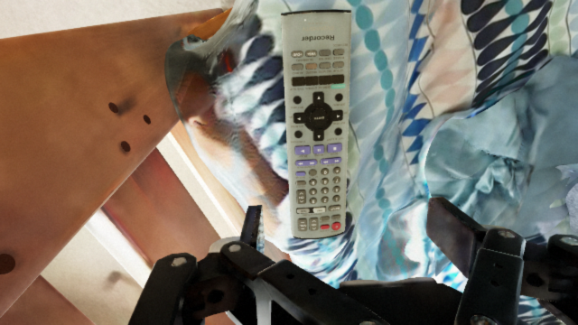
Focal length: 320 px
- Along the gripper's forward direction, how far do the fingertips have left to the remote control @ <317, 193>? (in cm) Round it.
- 10 cm.
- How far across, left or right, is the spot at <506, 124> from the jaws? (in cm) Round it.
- Right 24 cm.
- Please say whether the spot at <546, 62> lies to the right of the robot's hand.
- Yes.
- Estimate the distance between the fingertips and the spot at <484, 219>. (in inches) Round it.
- 14 in.
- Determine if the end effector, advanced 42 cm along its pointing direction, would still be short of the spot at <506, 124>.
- No.
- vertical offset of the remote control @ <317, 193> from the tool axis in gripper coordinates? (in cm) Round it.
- Down 3 cm.
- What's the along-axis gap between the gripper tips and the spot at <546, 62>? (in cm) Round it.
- 20 cm.
